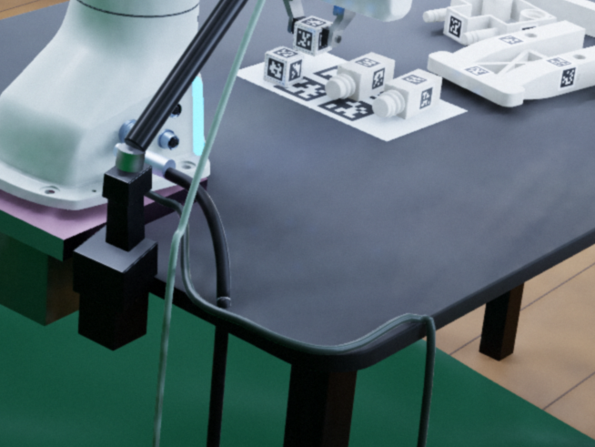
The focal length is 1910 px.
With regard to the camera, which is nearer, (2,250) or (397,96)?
(2,250)

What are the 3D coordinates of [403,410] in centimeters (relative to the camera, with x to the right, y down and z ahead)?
(15.5, 27.3, 278.9)

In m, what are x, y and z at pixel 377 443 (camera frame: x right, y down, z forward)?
(0.112, 0.311, 2.689)

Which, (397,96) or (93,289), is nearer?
(93,289)

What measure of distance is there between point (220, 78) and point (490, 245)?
0.413m

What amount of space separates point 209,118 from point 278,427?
0.927 metres

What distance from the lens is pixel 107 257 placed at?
1524 mm

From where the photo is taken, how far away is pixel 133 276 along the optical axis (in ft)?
4.982

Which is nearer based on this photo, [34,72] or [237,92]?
[34,72]

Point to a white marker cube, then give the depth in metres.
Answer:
(307, 40), 1.955 metres

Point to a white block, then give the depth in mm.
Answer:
(359,79), 1903 mm

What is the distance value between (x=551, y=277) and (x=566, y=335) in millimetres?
200

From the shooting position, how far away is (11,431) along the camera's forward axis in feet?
8.642

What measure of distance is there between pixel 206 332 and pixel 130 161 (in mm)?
1443

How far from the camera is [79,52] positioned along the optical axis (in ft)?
5.295

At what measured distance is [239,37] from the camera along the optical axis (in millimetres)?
2047

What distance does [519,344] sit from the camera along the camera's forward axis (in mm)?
3009

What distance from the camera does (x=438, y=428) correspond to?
108.44 inches

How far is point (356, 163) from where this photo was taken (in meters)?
1.779
